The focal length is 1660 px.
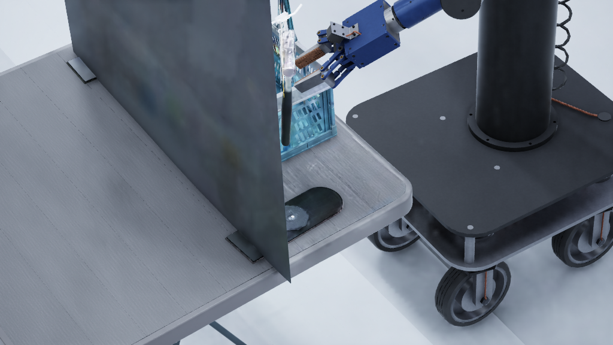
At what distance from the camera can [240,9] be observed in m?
2.489

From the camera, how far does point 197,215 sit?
289.7cm

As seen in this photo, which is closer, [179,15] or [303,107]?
[179,15]

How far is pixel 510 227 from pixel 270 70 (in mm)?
1129

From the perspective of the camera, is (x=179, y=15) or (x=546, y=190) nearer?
(x=179, y=15)

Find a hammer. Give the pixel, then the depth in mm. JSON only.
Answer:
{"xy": [287, 103], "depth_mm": 2772}

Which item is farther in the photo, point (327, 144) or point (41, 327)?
point (327, 144)

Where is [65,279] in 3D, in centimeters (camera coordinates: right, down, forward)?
(-40.5, 18.0, 279.5)

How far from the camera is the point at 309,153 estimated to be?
118.39 inches

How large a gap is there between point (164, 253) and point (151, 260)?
0.083 feet

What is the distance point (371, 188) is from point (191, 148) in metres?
0.325

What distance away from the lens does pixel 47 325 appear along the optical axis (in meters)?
2.718

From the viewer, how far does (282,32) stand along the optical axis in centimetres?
265.5

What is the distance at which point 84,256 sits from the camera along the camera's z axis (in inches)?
111.60

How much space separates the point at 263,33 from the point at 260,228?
0.432 meters

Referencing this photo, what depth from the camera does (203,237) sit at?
2.856m

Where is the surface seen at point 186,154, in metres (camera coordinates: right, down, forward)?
(-0.211, -0.031, 2.923)

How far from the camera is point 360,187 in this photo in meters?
2.933
